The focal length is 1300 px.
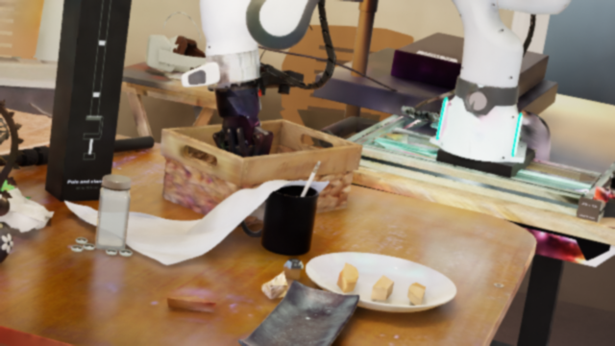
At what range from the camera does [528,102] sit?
2866 millimetres

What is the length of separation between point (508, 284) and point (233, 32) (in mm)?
595

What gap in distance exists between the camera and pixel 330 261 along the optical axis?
193.9 cm

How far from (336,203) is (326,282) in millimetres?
421

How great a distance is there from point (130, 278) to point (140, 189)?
0.449m

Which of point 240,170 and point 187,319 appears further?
point 240,170

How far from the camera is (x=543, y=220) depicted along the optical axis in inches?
93.69

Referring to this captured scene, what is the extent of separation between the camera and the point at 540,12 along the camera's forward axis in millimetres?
2384

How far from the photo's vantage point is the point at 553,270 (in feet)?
11.646

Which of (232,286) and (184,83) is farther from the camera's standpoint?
(184,83)

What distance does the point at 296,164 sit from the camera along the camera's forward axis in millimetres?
2170

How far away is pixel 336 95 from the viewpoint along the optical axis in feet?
9.320

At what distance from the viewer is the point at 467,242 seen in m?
2.207

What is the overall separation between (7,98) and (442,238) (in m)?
1.979

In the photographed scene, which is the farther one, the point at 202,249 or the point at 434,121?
the point at 434,121

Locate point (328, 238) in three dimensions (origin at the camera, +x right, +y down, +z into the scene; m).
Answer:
(0.034, 0.107, 2.118)

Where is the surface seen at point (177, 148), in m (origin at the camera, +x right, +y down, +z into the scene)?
(-0.216, -0.041, 2.168)

